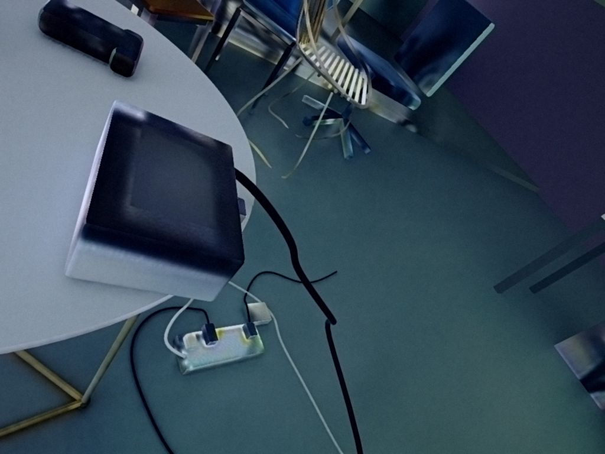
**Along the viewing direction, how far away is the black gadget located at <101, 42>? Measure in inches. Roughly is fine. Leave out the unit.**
15

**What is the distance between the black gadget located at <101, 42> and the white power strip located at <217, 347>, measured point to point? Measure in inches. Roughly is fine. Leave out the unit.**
31

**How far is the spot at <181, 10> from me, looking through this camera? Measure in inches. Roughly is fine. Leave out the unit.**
51

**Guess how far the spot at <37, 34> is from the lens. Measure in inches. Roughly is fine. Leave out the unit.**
14

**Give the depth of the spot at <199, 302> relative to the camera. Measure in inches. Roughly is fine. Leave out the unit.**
43

